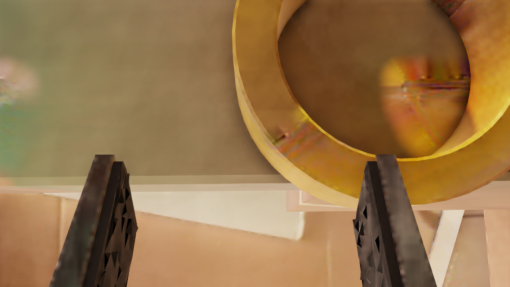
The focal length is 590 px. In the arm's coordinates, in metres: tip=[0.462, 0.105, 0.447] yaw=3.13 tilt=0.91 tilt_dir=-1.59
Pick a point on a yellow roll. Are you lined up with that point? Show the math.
Yellow roll: pixel (337, 166)
Going straight down, the gripper lands at: (248, 225)
Error right in the picture ≈ 0.027 m
Error up in the picture ≈ 0.011 m
Picture right, in the arm's axes = (cos(yaw), sin(yaw)) = (cos(3.13), sin(3.13)) = (-1.000, 0.012)
Picture up, in the arm's axes = (-sin(yaw), cos(yaw)) = (-0.012, -1.000)
Move = error right × picture right + error up × picture up = 0.027 × (-1.000, 0.012) + 0.011 × (-0.012, -1.000) = (-0.027, -0.011) m
New position = tip + move = (0.462, 0.105) + (-0.027, -0.011) = (0.435, 0.094) m
Length of the move = √((-0.027)² + (-0.011)²) = 0.029 m
Lined up (within 0.02 m)? 0.029 ≥ 0.02, so no
